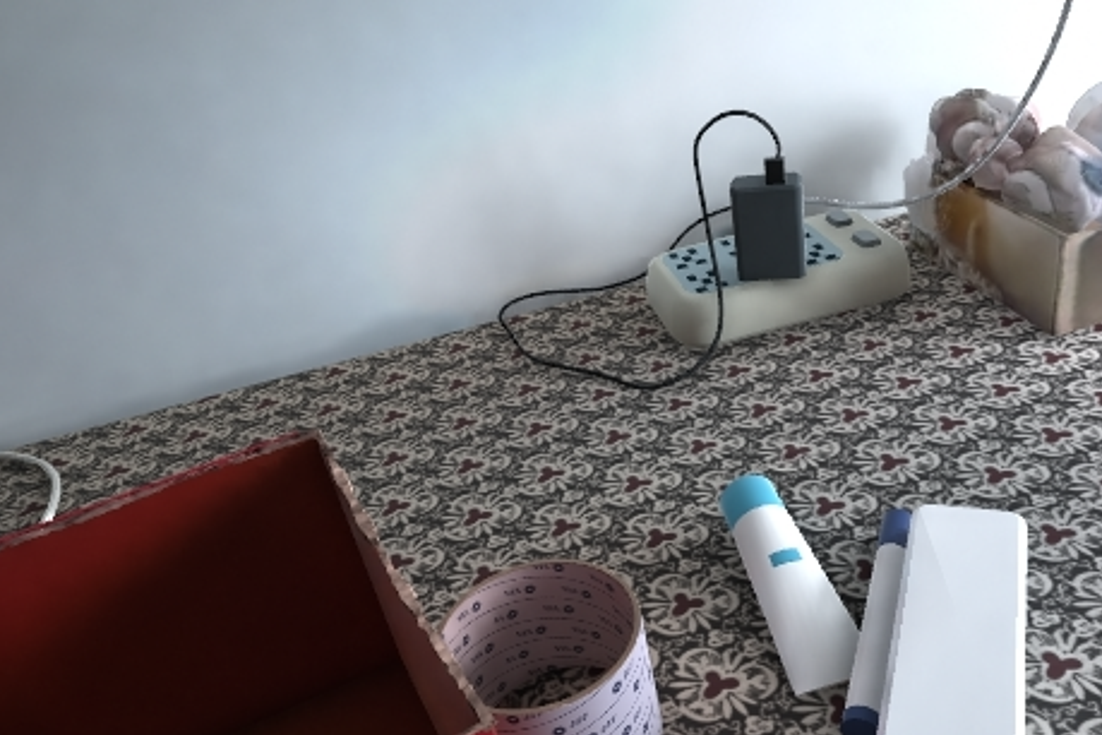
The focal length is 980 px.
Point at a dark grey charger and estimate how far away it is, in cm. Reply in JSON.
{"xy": [764, 255], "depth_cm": 62.7}
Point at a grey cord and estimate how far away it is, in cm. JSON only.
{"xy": [1069, 3], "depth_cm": 53.5}
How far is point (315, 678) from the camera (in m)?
0.417
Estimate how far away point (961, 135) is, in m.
0.666
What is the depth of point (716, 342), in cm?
61.7
